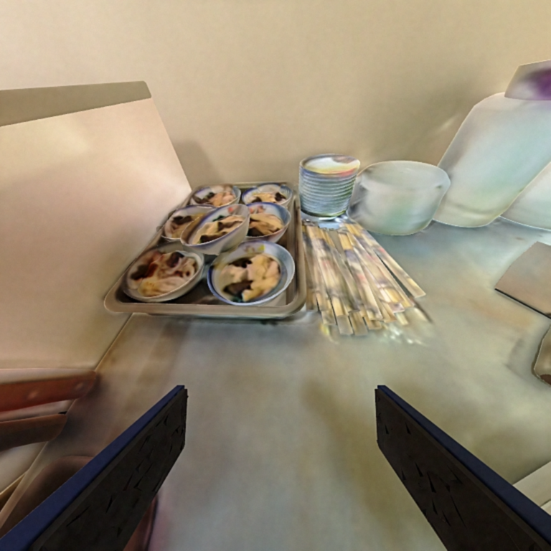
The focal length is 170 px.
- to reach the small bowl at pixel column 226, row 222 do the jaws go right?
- No.
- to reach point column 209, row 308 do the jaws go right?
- No.
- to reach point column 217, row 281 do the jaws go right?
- No.
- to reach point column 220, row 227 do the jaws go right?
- No.
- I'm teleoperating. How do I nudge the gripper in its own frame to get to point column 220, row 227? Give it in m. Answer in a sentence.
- You'd move 0.096 metres left, 0.168 metres up and 0.190 metres forward.
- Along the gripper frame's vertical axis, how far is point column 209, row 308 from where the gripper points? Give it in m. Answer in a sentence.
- Shift 0.038 metres up.
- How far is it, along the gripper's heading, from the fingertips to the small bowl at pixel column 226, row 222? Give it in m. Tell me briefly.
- 0.200 metres from the fingertips.
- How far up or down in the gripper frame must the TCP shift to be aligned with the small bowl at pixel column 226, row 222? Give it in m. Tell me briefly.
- 0.182 metres up in the wrist view.
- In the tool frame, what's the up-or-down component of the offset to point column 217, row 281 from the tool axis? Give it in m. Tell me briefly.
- Around 0.075 metres up, I think.
